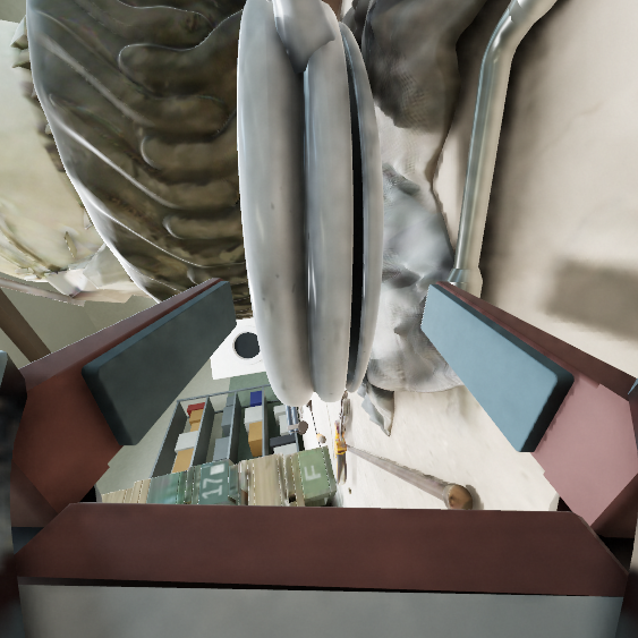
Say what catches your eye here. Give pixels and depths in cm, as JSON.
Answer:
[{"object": "chrome socket wrench", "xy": [485, 121], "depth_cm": 9.4}, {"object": "large grey ring", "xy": [291, 56], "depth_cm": 11.4}, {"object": "long rusty rod", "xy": [461, 499], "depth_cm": 13.3}, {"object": "yellow black pliers", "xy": [342, 478], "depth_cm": 44.7}]

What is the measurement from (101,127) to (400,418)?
1.786ft

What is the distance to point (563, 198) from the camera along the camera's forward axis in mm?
79

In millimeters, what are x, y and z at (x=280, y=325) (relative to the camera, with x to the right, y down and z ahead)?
(-19, 5, 126)

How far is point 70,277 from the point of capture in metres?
0.619

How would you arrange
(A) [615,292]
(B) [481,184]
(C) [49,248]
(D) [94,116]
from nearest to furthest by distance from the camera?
(A) [615,292], (B) [481,184], (D) [94,116], (C) [49,248]

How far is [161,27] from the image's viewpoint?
347mm

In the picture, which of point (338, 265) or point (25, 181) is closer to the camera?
point (338, 265)

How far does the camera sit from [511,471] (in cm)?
10.7

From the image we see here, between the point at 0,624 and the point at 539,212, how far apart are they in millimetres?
135

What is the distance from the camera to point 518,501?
105mm

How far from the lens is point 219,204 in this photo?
42.3cm

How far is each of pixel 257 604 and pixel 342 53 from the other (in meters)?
0.172

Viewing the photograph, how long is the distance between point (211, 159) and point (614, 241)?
46.0cm

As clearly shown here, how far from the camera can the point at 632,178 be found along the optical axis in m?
0.063

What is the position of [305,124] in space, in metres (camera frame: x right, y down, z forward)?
(-0.005, -0.088, 0.114)

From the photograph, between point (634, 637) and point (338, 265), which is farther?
point (338, 265)

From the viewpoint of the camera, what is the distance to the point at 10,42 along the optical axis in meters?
0.479
